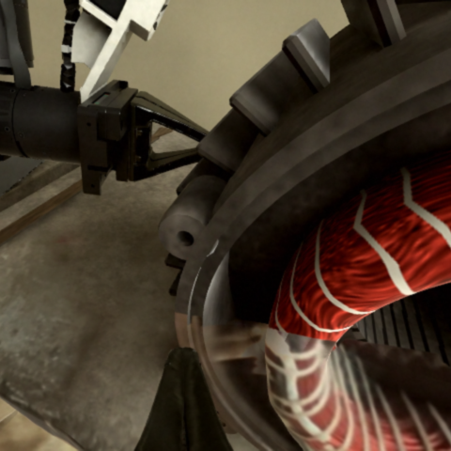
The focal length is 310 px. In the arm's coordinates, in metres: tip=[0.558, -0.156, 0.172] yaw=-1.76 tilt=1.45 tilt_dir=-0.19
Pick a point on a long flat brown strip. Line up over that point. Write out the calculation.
Long flat brown strip: at (49, 208)
Spot straight below the gripper: below the image
Offset right in the image ≈ -0.175 m
Offset up in the image ≈ 0.285 m
Image right, in the arm's axes = (cos(yaw), sin(yaw)) = (cos(-1.76), sin(-1.76)) = (-0.188, -0.982)
Image up, in the arm's axes = (-sin(yaw), cos(yaw)) = (0.982, -0.188)
Move = offset right × image right + offset up × image up = -0.175 × (-0.188, -0.982) + 0.285 × (0.982, -0.188) = (0.313, 0.118) m
Target = tip + move = (0.558, -0.156) + (0.313, 0.118) = (0.871, -0.038) m
Length of the move = √(0.313² + 0.118²) = 0.335 m
Lined up to begin with (within 0.02 m)? 0.335 ≥ 0.02, so no
